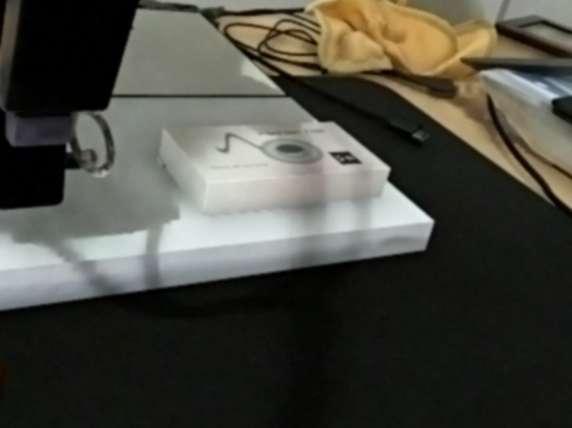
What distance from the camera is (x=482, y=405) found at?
0.253 metres

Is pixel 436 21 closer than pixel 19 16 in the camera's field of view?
No

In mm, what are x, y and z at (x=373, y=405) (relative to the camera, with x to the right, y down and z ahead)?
(29, 64, 241)

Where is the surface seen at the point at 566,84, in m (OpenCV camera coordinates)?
(0.192, -0.088, 0.493)

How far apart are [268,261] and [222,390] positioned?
0.070 meters

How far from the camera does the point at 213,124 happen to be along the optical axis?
1.206ft

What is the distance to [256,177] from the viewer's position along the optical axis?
29.2 cm

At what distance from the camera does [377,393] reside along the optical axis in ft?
0.808

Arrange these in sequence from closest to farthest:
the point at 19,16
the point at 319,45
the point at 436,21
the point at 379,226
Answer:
the point at 19,16, the point at 379,226, the point at 319,45, the point at 436,21

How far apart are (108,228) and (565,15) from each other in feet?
2.640

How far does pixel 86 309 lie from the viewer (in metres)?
0.250

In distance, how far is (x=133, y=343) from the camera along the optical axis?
0.790 feet

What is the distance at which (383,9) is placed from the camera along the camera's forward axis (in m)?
0.593

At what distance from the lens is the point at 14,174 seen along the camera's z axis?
0.719 ft

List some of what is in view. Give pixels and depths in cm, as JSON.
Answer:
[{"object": "small white box", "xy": [232, 183], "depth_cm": 28.6}, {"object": "round disc", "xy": [74, 161], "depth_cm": 24.8}]

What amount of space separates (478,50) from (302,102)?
188 millimetres

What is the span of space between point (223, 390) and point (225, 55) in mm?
275

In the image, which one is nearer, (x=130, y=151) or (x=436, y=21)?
(x=130, y=151)
